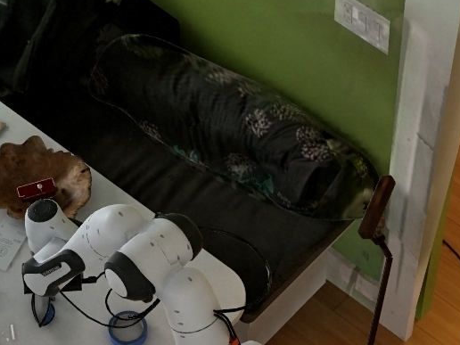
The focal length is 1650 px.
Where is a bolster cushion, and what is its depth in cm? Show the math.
Position in the image: (221, 109)
Endpoints: (214, 170), (258, 83)
Size in the image = sqrt((258 - 214)^2 + (170 - 83)^2) = 97 px
Real size ≈ 27.4 cm
Depth = focal length * real size / size in the image = 1650 * 27.4 / 97 = 466.1 cm
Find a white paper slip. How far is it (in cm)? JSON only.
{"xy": [9, 227], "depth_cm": 421.6}
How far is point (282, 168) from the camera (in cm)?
447.3
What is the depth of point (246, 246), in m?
4.45
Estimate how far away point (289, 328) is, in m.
4.91
